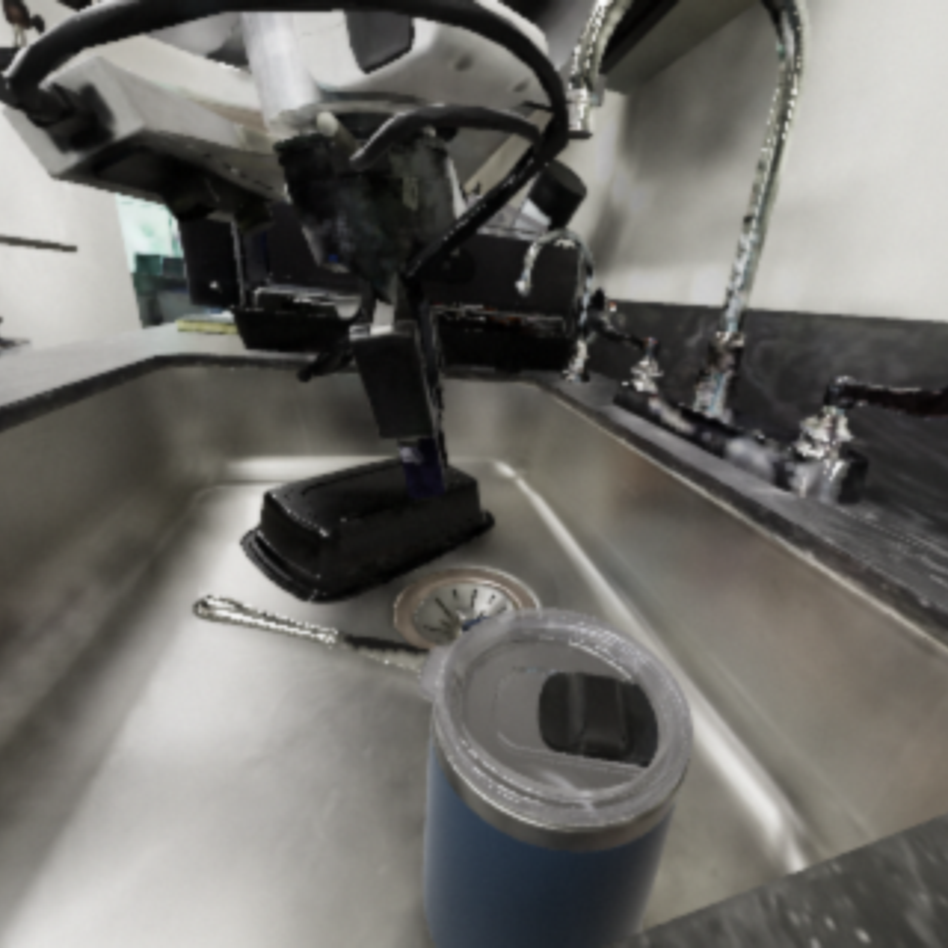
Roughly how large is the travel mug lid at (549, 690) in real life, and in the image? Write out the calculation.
Actual size ≈ 8.5 cm
Opposite edges: (509, 610), (615, 823)
Size in pixels = sqrt((615 - 509)^2 + (823 - 610)^2) = 238 px
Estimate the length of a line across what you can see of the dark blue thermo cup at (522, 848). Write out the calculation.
Actual size ≈ 7.4 cm
Opposite edges: (426, 826), (654, 879)
Size in pixels = sqrt((654 - 426)^2 + (879 - 826)^2) = 234 px
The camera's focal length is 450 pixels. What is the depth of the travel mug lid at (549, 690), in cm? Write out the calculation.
Distance = focal length * actual size / size in pixels = 450 * 8.5 / 238 = 16.1 cm
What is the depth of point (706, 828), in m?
0.221
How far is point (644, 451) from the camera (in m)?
0.342
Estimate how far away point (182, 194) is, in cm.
18.2
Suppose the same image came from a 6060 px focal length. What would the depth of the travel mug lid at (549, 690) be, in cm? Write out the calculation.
Distance = focal length * actual size / size in pixels = 6060 * 8.5 / 238 = 216.4 cm
